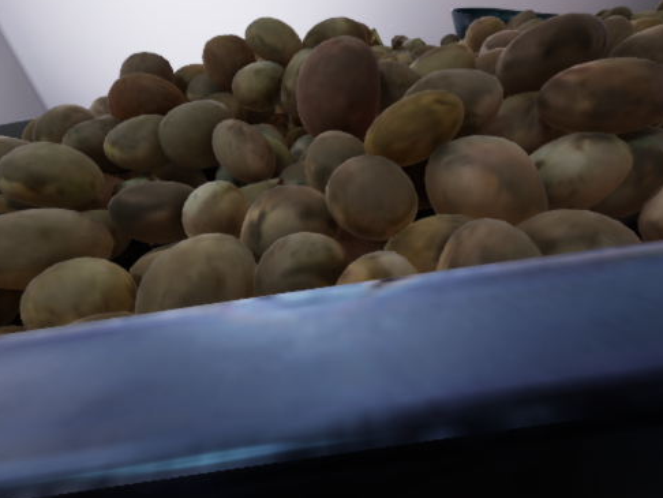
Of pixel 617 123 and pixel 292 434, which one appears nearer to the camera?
pixel 292 434

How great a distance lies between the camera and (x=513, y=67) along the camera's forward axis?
14.2 cm

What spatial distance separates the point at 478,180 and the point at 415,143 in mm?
27

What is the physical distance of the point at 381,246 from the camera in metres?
0.14

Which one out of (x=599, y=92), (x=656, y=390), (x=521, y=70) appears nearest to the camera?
(x=656, y=390)

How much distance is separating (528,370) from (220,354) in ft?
0.14

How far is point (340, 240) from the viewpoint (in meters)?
0.14

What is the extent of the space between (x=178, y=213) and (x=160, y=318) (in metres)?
0.10

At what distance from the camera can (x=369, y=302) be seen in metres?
0.05

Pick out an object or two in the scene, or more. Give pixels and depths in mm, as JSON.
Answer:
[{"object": "potato", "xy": [326, 86], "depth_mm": 134}]

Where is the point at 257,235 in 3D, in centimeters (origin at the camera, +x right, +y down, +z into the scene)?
(-2.8, -0.6, 11.5)

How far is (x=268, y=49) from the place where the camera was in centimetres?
21.5

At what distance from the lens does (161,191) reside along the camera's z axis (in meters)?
0.14

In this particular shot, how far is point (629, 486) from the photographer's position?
42 millimetres

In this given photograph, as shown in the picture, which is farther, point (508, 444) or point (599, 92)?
point (599, 92)

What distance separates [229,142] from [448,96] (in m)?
0.12

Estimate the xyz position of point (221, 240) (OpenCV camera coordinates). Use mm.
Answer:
(-37, -4, 103)

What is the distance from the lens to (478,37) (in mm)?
272
